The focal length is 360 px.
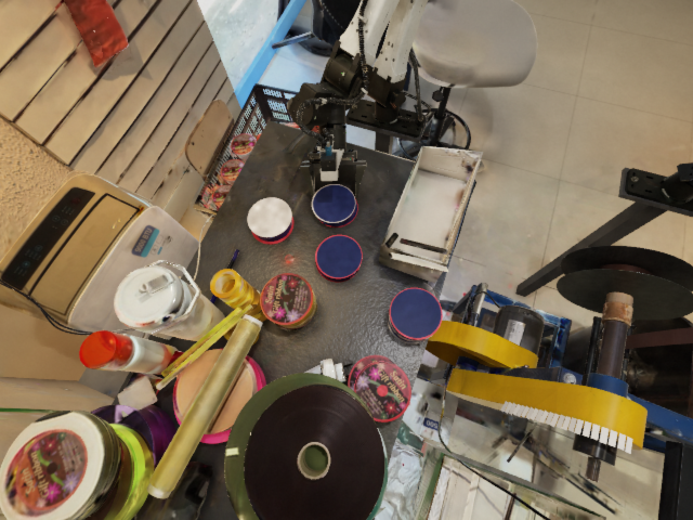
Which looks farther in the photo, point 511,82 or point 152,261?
point 511,82

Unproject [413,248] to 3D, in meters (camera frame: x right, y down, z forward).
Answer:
(0.143, -0.024, 0.761)

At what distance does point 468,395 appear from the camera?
0.86 meters

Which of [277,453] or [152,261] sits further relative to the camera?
[152,261]

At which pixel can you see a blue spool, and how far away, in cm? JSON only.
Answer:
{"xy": [338, 207], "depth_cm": 77.6}

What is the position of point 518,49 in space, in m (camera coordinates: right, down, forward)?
(0.577, -0.707, 1.198)

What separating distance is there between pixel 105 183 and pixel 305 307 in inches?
27.08

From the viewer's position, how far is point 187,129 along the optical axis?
65.80 inches

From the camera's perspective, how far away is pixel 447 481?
1.08m

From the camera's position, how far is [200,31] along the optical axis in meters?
1.55

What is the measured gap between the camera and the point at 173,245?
41.65 inches

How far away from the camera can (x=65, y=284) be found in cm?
84.6

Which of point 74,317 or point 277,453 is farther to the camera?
point 74,317

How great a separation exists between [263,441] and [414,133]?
77.2cm

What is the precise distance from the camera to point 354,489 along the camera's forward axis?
1.487 feet

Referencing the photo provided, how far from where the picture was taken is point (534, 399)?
693 millimetres

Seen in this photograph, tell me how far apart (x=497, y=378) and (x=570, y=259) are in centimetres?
30.2

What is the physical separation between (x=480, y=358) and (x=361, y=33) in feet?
3.13
